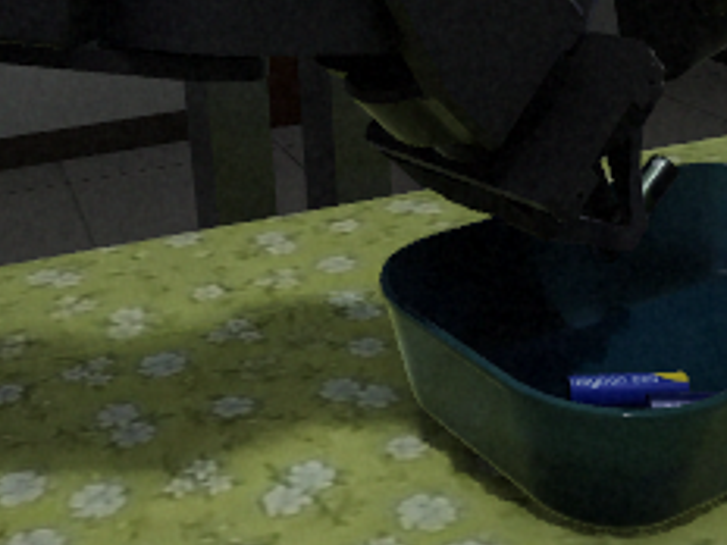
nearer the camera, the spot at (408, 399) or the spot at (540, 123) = the spot at (540, 123)
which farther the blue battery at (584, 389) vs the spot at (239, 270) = the spot at (239, 270)
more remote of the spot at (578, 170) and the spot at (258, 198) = the spot at (258, 198)
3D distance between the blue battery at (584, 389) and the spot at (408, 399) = 7.6 cm
